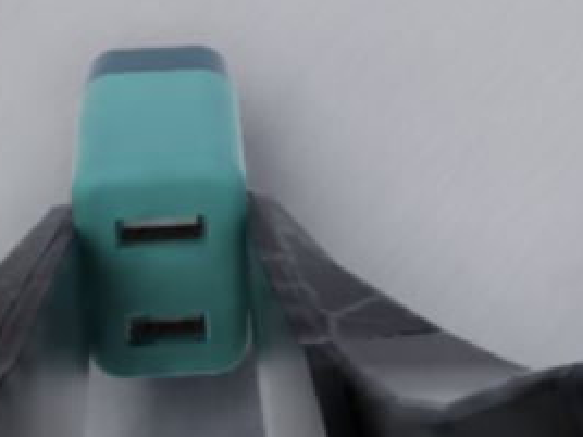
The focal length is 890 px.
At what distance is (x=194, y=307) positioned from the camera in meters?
0.138

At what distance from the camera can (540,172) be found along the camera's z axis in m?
0.197

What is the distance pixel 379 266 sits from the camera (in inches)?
7.31

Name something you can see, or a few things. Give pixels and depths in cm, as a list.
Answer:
- teal cube plug (194,275): 13.5 cm

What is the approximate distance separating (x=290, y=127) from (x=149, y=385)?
0.063 meters

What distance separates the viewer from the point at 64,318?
0.115 m

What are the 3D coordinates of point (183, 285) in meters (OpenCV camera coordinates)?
(-0.017, 0.010, 0.136)

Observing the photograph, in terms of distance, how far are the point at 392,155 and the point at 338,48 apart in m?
0.029

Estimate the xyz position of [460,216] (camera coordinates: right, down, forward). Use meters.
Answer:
(0.035, -0.001, 0.192)

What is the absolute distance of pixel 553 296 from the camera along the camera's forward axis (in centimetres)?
18.7

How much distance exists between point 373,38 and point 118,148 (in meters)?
0.095

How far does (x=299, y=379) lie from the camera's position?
8.9 centimetres

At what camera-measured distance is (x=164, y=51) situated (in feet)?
0.518

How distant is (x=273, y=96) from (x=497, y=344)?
7.0 centimetres

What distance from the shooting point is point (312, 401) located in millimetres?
83
